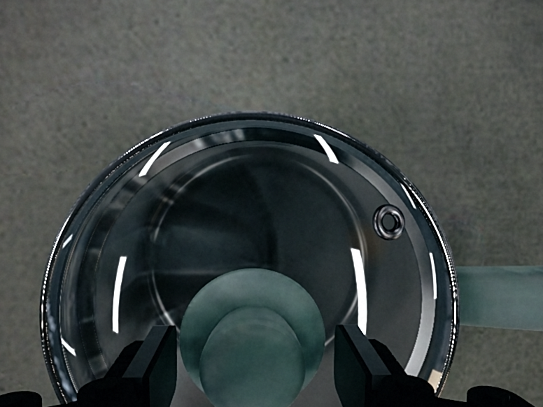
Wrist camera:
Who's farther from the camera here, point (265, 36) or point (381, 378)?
It's point (265, 36).
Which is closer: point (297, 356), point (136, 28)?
Should be point (297, 356).
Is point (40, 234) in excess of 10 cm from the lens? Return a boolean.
True
